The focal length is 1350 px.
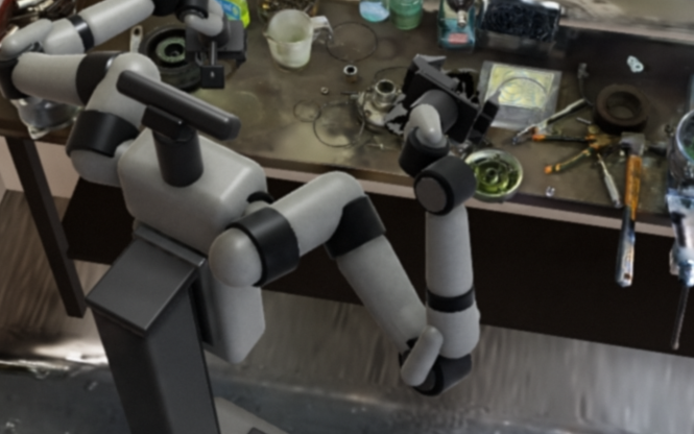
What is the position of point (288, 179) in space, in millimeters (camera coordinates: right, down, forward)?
(-139, -88, 3217)

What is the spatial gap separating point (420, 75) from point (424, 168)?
0.153 meters

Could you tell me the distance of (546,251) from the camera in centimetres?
308.0

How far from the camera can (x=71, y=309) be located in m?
3.274

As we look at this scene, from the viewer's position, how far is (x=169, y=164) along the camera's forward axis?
5.913ft

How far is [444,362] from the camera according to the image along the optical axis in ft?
6.016

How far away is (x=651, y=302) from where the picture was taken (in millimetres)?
2996

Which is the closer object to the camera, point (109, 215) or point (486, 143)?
point (486, 143)

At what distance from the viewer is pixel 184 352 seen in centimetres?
200.1

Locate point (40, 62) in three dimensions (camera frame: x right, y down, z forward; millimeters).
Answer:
(-467, -236, 2057)

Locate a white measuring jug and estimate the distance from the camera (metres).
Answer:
(296, 45), 2.525 metres

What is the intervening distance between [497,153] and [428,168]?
0.746m

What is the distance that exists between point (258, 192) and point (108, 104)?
0.262 m

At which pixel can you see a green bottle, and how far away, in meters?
(378, 8), 2.637 meters

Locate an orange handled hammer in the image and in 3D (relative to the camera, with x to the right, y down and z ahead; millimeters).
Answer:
(624, 266), at (475, 85, 2308)

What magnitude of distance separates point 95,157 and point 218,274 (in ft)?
0.883

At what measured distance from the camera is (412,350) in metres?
1.827

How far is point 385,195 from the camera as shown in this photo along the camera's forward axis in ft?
10.444

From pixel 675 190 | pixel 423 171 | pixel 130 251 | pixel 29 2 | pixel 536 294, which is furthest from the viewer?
pixel 536 294

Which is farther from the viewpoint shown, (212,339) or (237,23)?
(237,23)
